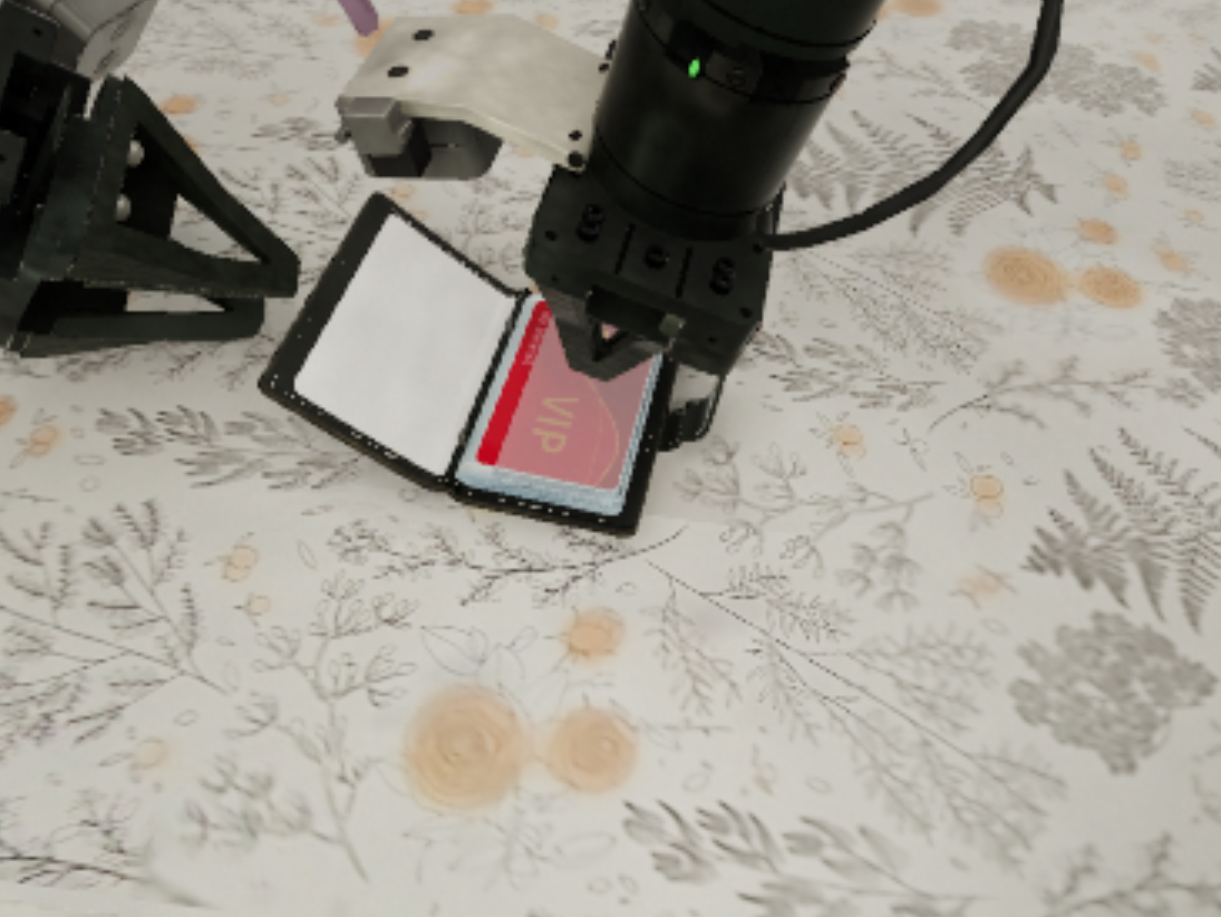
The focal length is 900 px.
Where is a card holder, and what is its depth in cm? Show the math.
Location: (389, 316)
Edges: (311, 292), (651, 473)
Size in the image = sqrt((651 - 311)^2 + (473 - 292)^2) = 385 px
True size: about 14.2 cm
Distance from the camera = focal length * true size / size in the image = 900 * 14.2 / 385 = 33.2 cm
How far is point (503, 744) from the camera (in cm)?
29.0
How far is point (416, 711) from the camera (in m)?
0.294
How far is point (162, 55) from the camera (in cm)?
48.4
